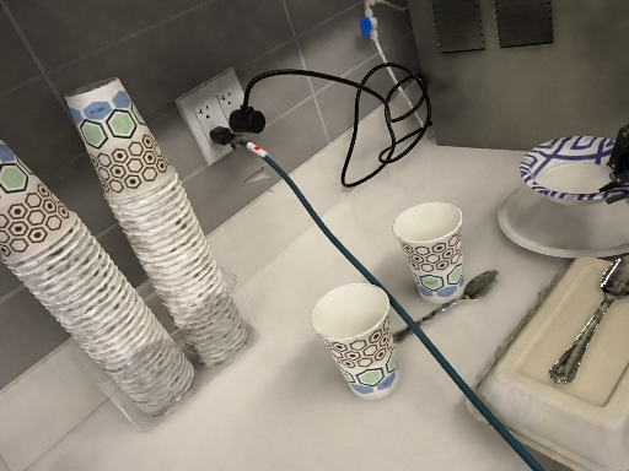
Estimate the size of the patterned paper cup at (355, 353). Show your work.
Physical span ≈ 13.1 cm
Edge pixels: (346, 284), (361, 397)
Apparent span = √((361 - 346)² + (397 - 284)²) = 114 px
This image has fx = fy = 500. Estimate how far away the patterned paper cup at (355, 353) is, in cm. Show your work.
Distance from the camera = focal length × physical span / apparent span = 500 × 13.1 / 114 = 57.5 cm
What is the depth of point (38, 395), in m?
0.658
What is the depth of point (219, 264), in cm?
82.1
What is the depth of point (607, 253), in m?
0.622
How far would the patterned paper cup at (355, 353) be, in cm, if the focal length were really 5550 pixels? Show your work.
Distance from the camera = focal length × physical span / apparent span = 5550 × 13.1 / 114 = 637.8 cm
